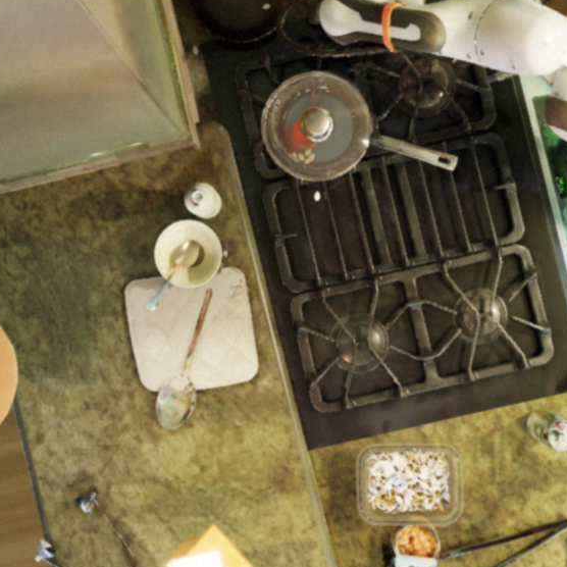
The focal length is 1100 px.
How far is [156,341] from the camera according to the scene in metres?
1.889

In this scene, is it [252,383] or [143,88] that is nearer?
[143,88]

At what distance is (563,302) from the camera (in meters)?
2.067

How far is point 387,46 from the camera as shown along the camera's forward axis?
1686mm

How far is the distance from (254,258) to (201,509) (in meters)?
0.442

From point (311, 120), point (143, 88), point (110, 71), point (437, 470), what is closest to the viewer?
point (110, 71)

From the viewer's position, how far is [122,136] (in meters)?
1.630

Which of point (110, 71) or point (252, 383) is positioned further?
point (252, 383)

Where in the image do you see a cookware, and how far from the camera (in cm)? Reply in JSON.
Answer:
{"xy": [321, 108], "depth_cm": 188.7}

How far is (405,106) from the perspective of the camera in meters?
2.057

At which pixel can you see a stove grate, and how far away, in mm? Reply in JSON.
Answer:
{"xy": [270, 212], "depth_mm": 2036}

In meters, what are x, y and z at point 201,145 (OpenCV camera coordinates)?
(-0.143, -0.241, 1.893)

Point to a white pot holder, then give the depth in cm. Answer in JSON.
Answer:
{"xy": [183, 306], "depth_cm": 188.9}

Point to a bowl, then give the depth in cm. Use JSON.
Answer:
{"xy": [179, 232], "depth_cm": 187.1}

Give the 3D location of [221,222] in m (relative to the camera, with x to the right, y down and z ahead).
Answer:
(-0.107, -0.105, 1.896)

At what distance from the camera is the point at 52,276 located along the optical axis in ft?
6.225

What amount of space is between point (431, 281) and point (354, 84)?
40.7 cm

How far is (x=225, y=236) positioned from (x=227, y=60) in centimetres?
37.7

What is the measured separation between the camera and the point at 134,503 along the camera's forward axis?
6.247ft

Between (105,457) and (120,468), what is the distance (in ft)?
0.108

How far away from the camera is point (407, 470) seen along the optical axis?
2.026m
